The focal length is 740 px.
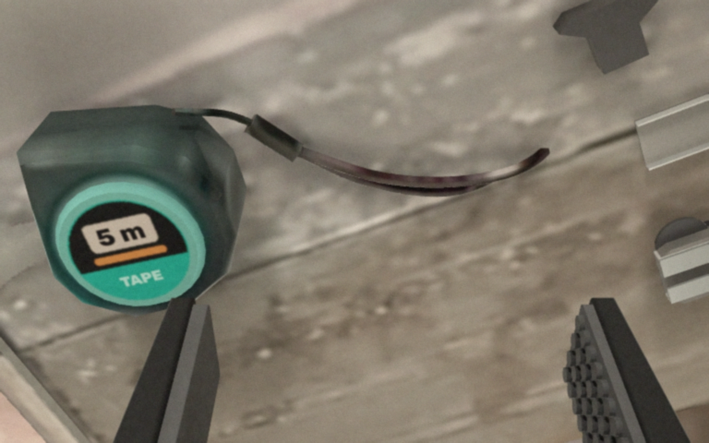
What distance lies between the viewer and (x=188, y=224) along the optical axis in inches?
8.96

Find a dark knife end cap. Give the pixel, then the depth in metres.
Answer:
[616,49], 0.236 metres

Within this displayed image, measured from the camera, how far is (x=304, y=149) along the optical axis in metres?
0.26

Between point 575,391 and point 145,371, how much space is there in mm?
82

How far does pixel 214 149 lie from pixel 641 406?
0.538 ft

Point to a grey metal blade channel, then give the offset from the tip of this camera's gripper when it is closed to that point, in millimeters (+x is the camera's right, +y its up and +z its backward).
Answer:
(672, 129), offset (105, 50, -103)

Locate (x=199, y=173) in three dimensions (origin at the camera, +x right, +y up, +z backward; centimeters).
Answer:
(-4.7, 1.5, -22.6)

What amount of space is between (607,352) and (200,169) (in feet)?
0.46

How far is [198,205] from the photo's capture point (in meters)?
0.23

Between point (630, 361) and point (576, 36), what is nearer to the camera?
point (630, 361)

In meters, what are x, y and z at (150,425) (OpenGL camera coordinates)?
(-0.033, -0.032, -0.117)

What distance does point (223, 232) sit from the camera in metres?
0.23

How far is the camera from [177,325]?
0.445ft

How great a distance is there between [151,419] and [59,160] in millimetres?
125

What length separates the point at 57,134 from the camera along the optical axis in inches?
9.11

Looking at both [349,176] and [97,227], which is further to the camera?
[349,176]

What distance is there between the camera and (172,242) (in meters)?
0.23

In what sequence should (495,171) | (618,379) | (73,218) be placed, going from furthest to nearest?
(495,171) → (73,218) → (618,379)

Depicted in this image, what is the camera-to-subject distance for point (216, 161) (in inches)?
9.43
